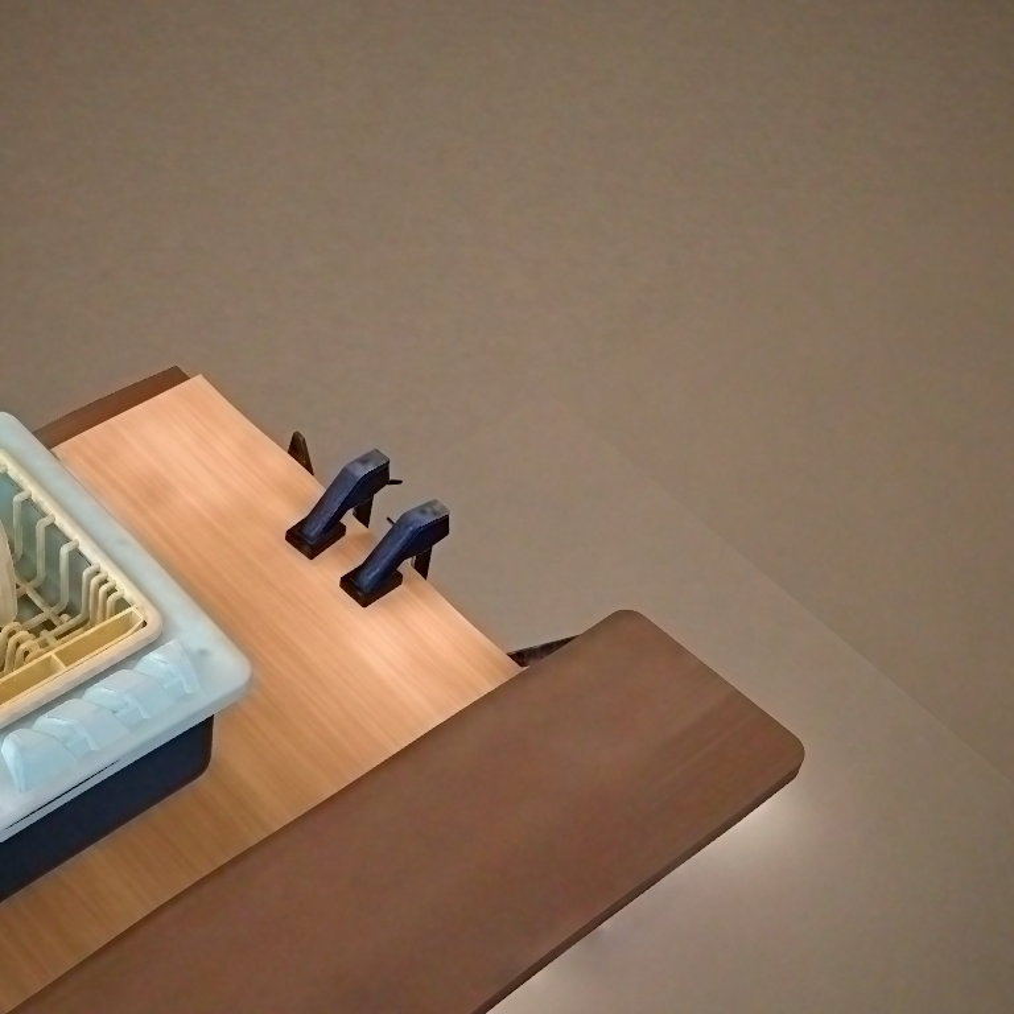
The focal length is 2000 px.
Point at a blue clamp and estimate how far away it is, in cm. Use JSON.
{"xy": [409, 526], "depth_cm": 126.8}
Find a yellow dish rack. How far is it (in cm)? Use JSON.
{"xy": [46, 685], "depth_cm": 109.1}
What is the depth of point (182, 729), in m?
1.10
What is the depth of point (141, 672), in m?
1.11
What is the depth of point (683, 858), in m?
1.07
